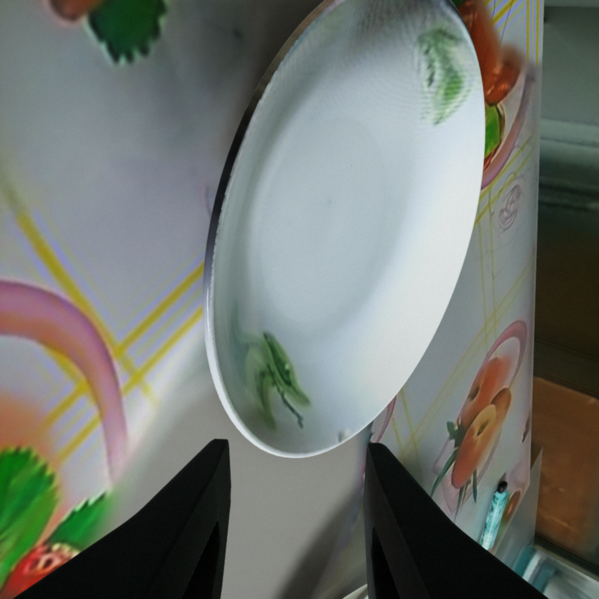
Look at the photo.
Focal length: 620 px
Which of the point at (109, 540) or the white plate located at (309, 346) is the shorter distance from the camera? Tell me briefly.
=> The point at (109, 540) is nearer.
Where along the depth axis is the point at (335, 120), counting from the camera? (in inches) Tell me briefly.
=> It's 8.3 inches away.
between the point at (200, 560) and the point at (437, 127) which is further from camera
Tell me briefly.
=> The point at (437, 127) is deeper.
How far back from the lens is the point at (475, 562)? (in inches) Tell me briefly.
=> The point at (475, 562) sits about 2.8 inches away.
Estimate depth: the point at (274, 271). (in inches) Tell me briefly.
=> Estimated at 8.2 inches.
